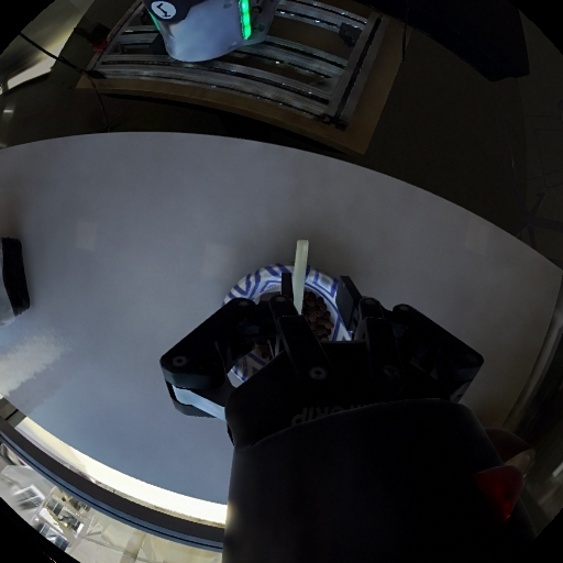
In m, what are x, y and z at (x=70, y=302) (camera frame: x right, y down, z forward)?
(-0.315, 0.032, 0.278)

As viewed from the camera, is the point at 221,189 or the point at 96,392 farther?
the point at 96,392

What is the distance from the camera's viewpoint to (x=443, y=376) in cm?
8.4

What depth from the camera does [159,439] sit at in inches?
12.85

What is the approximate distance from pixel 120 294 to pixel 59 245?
5.37 inches

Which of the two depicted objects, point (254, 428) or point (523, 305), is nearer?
point (254, 428)

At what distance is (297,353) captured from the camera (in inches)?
3.24

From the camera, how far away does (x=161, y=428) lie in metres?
0.321

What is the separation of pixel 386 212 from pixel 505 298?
0.268m

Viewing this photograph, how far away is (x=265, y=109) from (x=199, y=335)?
357mm

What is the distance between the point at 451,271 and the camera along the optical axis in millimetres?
279

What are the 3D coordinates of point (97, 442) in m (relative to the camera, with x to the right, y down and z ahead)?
(-0.380, 0.332, 0.336)

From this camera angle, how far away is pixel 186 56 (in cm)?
23.2

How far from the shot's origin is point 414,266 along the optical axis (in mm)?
277

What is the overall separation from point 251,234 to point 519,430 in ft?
2.404

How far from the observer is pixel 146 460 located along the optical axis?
13.39 inches

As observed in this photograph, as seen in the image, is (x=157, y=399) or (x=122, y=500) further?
(x=122, y=500)
